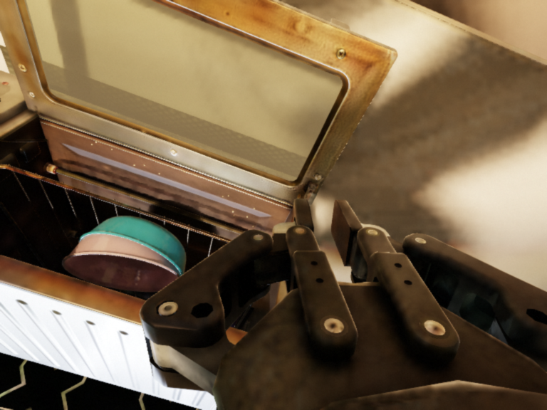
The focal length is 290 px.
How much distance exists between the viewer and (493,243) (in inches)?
17.57

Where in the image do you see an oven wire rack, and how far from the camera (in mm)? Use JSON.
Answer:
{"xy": [43, 179], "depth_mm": 294}

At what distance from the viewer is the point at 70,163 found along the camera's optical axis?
38.3 cm

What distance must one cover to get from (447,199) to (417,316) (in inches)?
15.27

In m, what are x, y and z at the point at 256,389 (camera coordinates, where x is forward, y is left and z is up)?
(0.064, 0.004, -0.040)

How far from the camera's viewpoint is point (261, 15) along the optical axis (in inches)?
8.88

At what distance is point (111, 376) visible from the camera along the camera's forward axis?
390 mm

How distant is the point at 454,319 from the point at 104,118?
14.39 inches

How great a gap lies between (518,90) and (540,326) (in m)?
0.316

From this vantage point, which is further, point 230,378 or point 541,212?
point 541,212

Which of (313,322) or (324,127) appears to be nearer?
(313,322)

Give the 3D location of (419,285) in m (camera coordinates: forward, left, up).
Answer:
(0.089, -0.044, -0.024)

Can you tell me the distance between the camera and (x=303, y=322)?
0.082 meters

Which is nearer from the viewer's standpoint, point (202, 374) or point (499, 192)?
point (202, 374)

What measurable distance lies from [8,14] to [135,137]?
0.470 feet

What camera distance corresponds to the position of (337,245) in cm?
15.8

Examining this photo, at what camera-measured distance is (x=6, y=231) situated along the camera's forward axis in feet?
1.148

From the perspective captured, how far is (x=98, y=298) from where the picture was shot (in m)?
0.228

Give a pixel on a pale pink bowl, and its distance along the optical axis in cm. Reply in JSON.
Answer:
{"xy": [120, 253], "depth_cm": 26.3}
